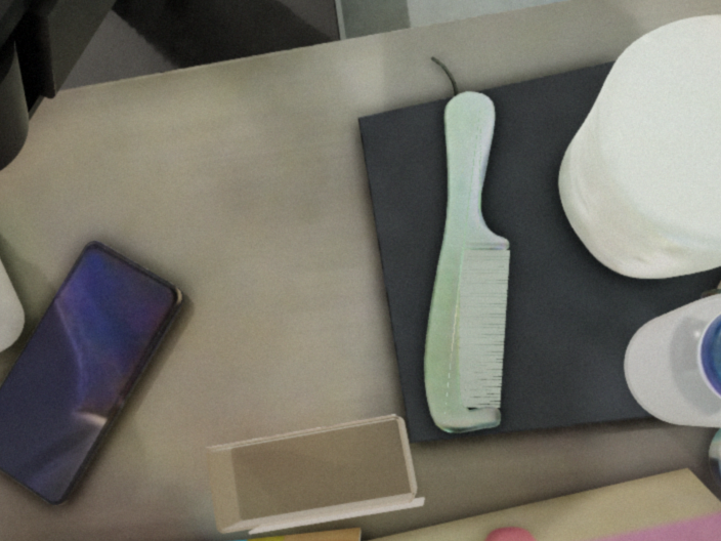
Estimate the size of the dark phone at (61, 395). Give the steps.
Real span ≈ 15.2 cm
Edge pixels: (12, 479), (140, 265)
Span in pixels = √((140 − 12)² + (479 − 265)²) = 249 px
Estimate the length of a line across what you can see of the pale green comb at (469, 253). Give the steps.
Real span ≈ 20.4 cm
Edge pixels: (459, 433), (479, 93)
Span in pixels = √((479 − 459)² + (433 − 93)²) = 341 px
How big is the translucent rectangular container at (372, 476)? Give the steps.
Real span ≈ 11.2 cm
Edge pixels: (211, 492), (411, 459)
Span in pixels = √((411 − 211)² + (492 − 459)²) = 203 px
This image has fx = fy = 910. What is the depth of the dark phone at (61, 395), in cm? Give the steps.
Depth = focal length × real span / span in pixels = 910 × 15.2 / 249 = 55.6 cm
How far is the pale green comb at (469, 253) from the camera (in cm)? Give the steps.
Depth = focal length × real span / span in pixels = 910 × 20.4 / 341 = 54.4 cm
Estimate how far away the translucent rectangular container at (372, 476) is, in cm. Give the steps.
Depth = focal length × real span / span in pixels = 910 × 11.2 / 203 = 50.2 cm
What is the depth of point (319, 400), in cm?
55.0
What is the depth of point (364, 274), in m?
0.56
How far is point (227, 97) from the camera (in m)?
0.60
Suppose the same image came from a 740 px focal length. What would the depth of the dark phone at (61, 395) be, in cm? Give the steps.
Depth = focal length × real span / span in pixels = 740 × 15.2 / 249 = 45.2 cm
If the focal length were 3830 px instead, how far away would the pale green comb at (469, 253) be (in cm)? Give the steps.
Depth = focal length × real span / span in pixels = 3830 × 20.4 / 341 = 229.1 cm
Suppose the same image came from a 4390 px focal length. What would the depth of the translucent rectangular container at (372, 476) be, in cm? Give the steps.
Depth = focal length × real span / span in pixels = 4390 × 11.2 / 203 = 242.2 cm
